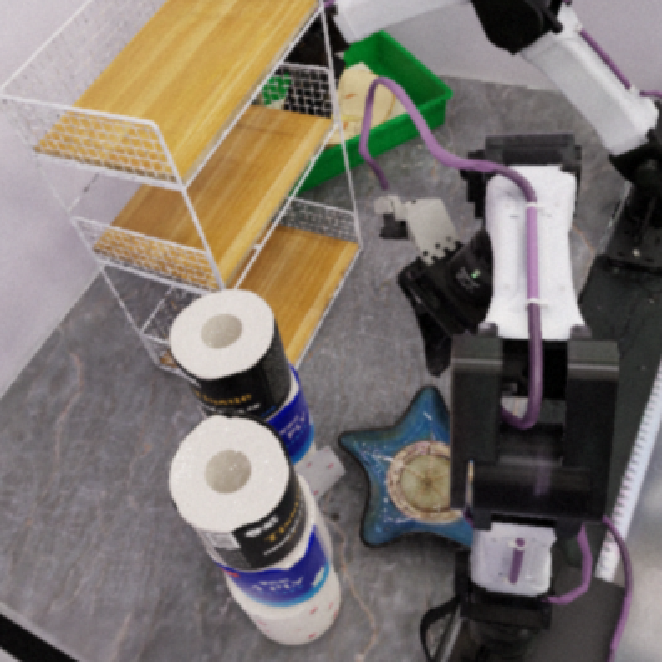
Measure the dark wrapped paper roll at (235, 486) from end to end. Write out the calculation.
Real size ≈ 14.3 cm
Endpoints: (202, 420), (275, 566)
Size in the image = √((275 − 202)² + (566 − 420)²) = 163 px
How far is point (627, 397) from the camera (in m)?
0.908
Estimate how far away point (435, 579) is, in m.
0.837
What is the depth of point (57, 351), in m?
1.156
